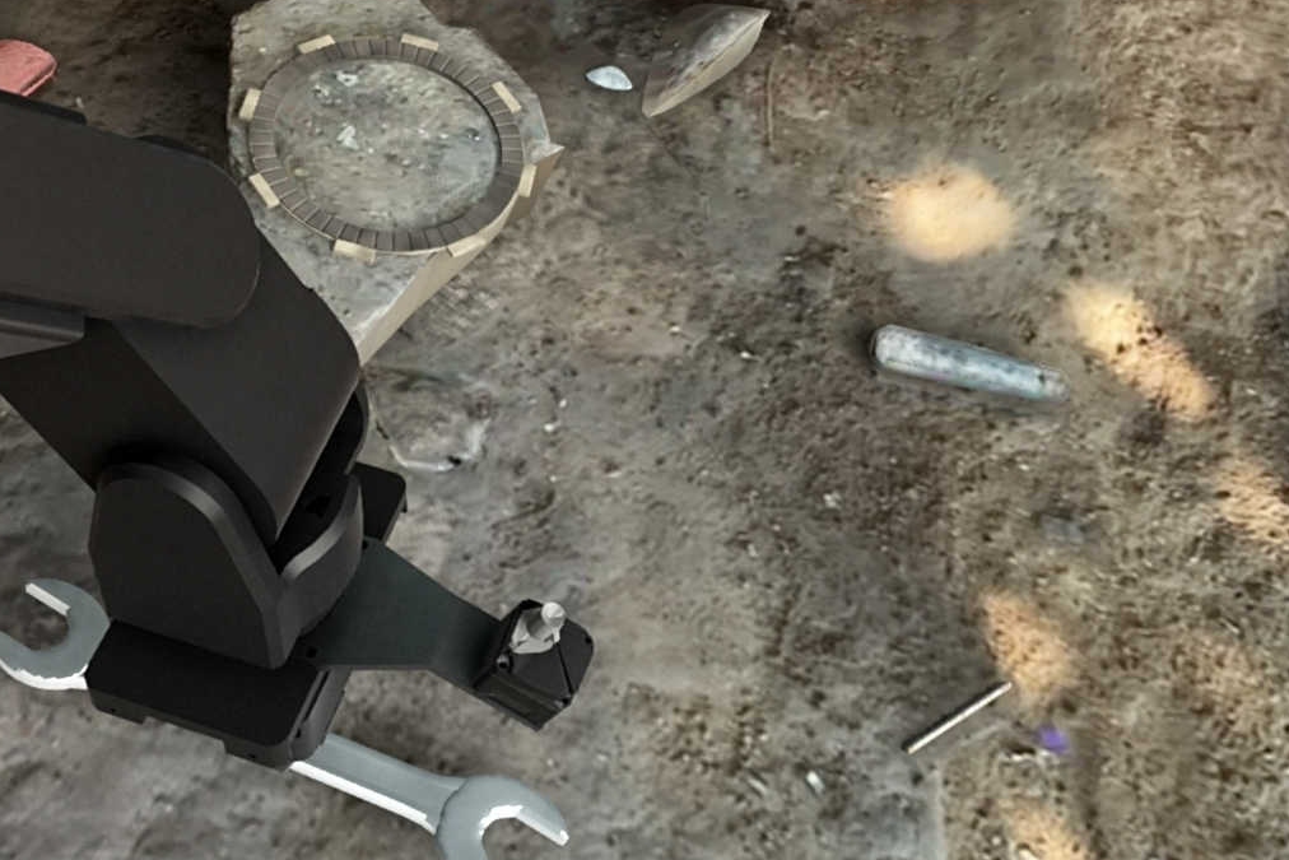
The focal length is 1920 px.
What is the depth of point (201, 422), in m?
0.47
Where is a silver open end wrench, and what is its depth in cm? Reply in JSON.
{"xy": [461, 847], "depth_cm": 64.4}
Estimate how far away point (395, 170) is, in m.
0.79
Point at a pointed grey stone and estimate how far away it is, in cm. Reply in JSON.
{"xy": [699, 56], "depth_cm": 90.5}
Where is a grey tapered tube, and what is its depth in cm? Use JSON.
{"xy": [940, 351], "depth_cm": 81.9}
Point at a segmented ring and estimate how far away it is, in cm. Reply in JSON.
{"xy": [319, 50], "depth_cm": 81.4}
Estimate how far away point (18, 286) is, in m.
0.42
